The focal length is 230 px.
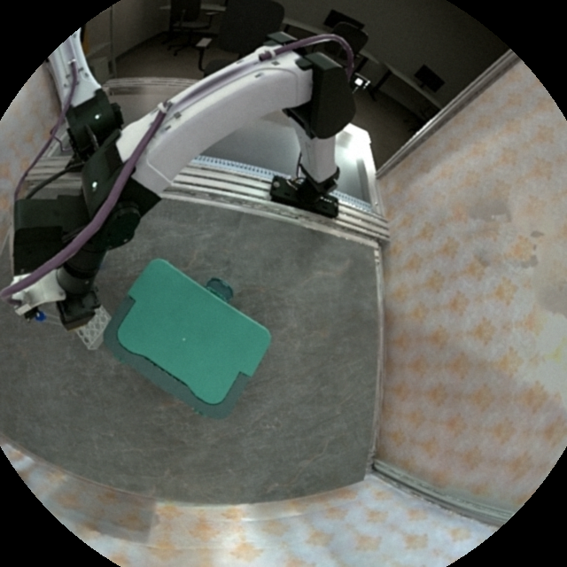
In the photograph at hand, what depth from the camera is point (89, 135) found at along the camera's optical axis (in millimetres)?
171

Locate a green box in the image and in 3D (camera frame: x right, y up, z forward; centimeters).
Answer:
[221, 348], at (-8.2, -8.7, 28.4)

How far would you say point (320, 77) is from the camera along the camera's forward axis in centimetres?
13.3

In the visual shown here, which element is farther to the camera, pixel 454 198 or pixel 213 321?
pixel 454 198

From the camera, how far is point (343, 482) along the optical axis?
1.363 feet

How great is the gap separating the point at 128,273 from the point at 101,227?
0.978 feet

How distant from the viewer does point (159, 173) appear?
0.511 feet

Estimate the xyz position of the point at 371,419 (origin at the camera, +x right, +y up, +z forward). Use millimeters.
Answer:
(233, -360, 490)

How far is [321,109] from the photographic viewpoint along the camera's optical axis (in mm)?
177

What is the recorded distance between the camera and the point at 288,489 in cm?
37.3

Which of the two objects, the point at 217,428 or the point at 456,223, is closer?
the point at 217,428

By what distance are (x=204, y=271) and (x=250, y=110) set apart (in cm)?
35.0

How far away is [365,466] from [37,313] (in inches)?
29.96

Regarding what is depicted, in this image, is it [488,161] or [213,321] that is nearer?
[213,321]

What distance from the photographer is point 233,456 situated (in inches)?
14.40

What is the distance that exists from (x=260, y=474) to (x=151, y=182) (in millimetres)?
552

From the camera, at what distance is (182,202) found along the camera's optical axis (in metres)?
0.474

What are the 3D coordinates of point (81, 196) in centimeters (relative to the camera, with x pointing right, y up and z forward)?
(-20.9, 9.0, 15.3)
